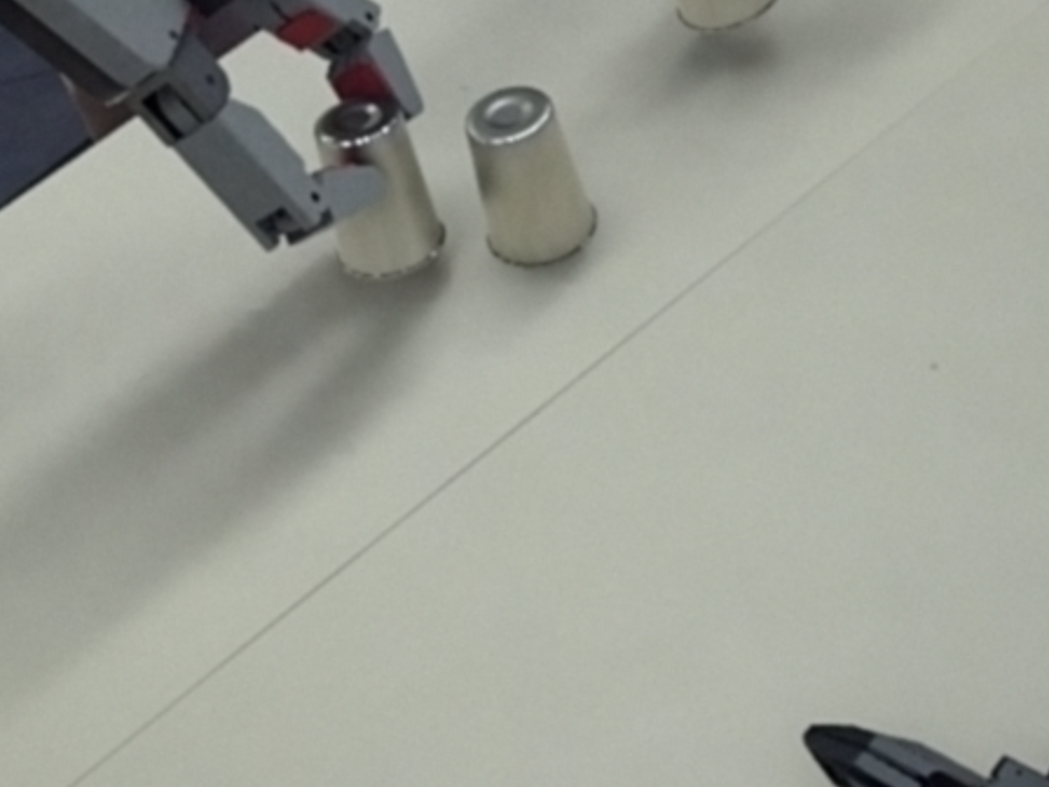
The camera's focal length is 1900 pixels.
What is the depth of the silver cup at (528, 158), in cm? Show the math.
Physical size ≈ 9.6 cm
Endpoints: (514, 86), (549, 264)
Apparent size = √((549 − 514)² + (264 − 86)²) = 181 px
Distance = focal length × physical size / apparent size = 1900 × 9.6 / 181 = 100.8 cm
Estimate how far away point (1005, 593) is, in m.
0.785
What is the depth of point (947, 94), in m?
1.011
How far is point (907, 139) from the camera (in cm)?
99.6
